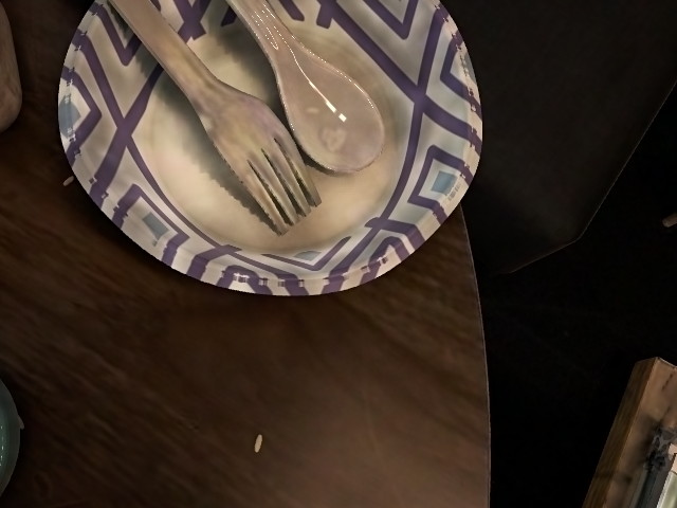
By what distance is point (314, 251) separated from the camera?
0.793 ft

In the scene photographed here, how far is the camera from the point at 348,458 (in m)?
0.230

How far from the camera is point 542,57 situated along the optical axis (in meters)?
1.124

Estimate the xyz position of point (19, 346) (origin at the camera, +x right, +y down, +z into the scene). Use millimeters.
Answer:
(-113, 33, 228)

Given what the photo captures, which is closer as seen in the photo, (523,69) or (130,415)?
(130,415)

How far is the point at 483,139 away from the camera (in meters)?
1.065

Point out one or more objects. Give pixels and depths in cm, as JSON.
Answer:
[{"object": "fork", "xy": [248, 125], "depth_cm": 22.9}]

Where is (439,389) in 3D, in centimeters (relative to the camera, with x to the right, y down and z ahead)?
(3.8, 5.1, 24.0)

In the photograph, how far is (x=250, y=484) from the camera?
0.734 ft

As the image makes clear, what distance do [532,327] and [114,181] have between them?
4.213 feet

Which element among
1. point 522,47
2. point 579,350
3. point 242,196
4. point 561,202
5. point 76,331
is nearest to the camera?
point 76,331

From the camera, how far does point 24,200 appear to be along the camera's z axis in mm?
243

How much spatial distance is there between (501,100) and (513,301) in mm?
489

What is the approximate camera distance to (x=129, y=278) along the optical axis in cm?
23.9

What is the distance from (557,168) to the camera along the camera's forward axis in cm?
106.6

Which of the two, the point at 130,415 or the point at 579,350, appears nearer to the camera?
the point at 130,415

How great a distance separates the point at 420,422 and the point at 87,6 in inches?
8.52

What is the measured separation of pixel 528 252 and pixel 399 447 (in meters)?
0.984
